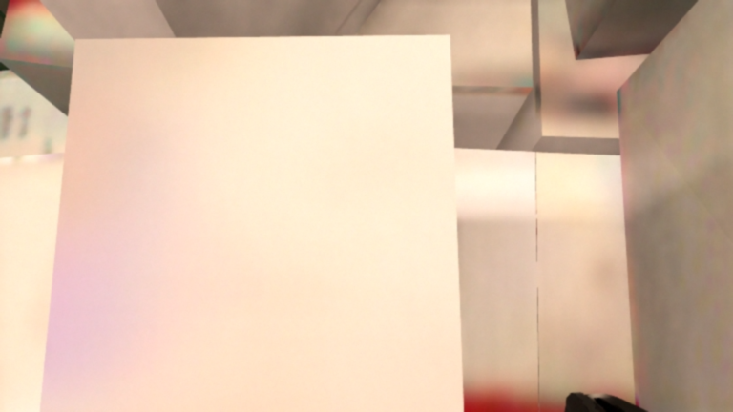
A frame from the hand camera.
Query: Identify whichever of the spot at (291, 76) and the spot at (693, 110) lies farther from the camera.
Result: The spot at (693, 110).
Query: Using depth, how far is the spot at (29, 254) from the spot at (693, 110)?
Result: 20.2cm.
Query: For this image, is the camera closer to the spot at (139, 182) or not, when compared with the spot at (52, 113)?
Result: Yes.
